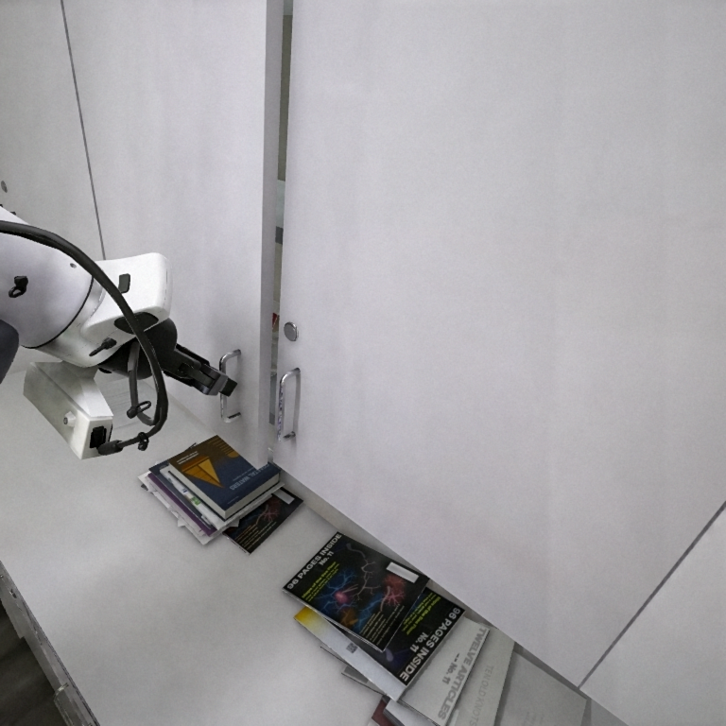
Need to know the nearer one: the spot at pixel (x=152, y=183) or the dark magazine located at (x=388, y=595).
Pretty sure it's the spot at pixel (x=152, y=183).

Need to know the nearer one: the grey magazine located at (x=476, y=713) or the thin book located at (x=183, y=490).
Pretty sure it's the grey magazine.

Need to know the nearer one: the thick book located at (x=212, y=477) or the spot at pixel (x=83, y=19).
Pretty sure it's the spot at pixel (x=83, y=19).

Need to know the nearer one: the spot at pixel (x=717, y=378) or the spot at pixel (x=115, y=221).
Pretty sure it's the spot at pixel (x=717, y=378).

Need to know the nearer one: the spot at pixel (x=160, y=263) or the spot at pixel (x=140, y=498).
Pretty sure it's the spot at pixel (x=160, y=263).

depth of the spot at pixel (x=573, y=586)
Around 377 millimetres.

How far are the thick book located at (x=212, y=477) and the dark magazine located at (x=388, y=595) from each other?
~532 millimetres

